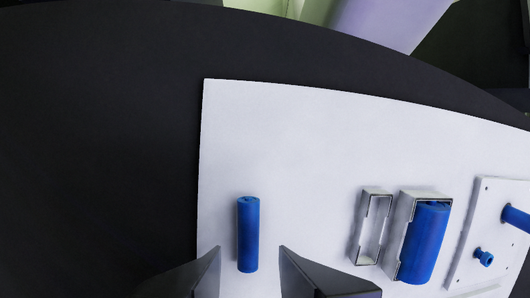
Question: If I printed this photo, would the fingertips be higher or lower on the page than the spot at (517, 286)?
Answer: higher

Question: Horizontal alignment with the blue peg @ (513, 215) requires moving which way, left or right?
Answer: right

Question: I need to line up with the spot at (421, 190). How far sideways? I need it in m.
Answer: right by 0.130 m

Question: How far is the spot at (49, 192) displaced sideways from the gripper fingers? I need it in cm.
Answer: left by 15.9 cm

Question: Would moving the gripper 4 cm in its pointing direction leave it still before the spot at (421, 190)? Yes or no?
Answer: no

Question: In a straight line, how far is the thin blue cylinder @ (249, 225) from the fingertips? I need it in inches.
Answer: 0.8 in

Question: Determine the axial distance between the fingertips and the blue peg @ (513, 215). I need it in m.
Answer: 0.007 m

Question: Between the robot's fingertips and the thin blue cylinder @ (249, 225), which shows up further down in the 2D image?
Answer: the robot's fingertips

